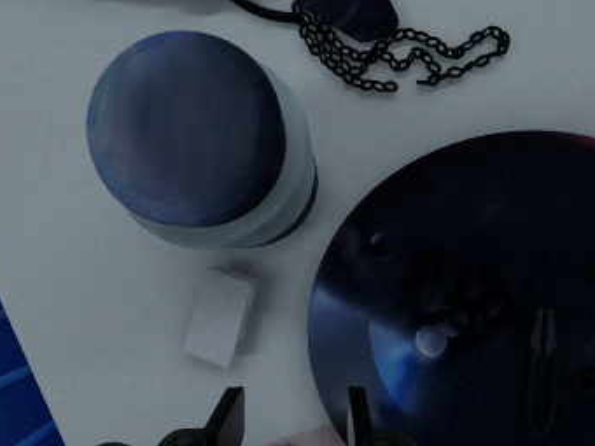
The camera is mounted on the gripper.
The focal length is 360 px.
Q: Relative to the gripper, is the spot at pixel <590, 170> on the left?
A. No B. Yes
A: A
Q: how far left right up down to get on the small white box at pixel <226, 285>
A. 4.6cm to the right, 4.1cm down B. 4.6cm to the left, 4.1cm down C. 4.6cm to the right, 4.1cm up D. 4.6cm to the left, 4.1cm up
A: D
Q: How should the jaws travel relative to themselves to get to the red rimmed dark dish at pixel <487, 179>?
A. 11.3cm to the left, 10.5cm up, 7.8cm forward B. 11.3cm to the right, 10.5cm down, 7.8cm forward C. 11.3cm to the left, 10.5cm down, 7.8cm forward D. 11.3cm to the right, 10.5cm up, 7.8cm forward
A: D
Q: I want to touch the spot at pixel <231, 280>. How should I move, in my own frame?
A. 4.3cm to the right, 4.4cm down, 6.1cm forward B. 4.3cm to the left, 4.4cm down, 6.1cm forward C. 4.3cm to the right, 4.4cm up, 6.1cm forward D. 4.3cm to the left, 4.4cm up, 6.1cm forward
A: D
Q: Looking down the gripper's axis, how far ahead of the tips is the small thread snips?
A. 18.3cm B. 29.6cm C. 11.3cm D. 7.0cm
A: D
Q: What's the approach-axis offset to the spot at pixel <590, 170> from the fingertips?
A. 13.3cm B. 7.5cm
A: B
